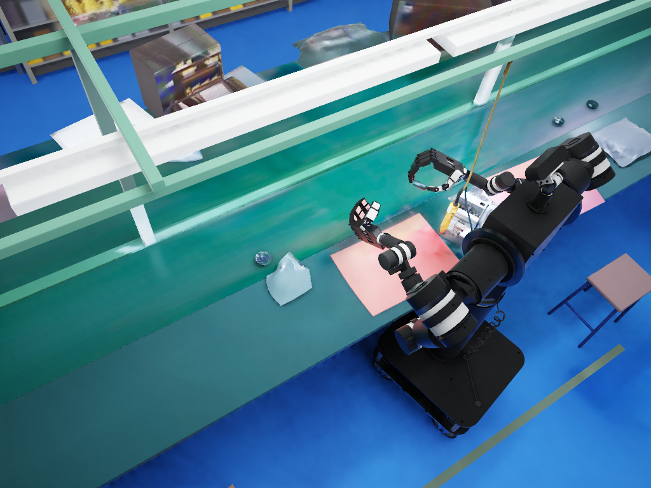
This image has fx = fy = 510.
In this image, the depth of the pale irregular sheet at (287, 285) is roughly 215 cm.
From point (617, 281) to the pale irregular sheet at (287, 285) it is 183 cm.
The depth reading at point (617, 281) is 274 cm.
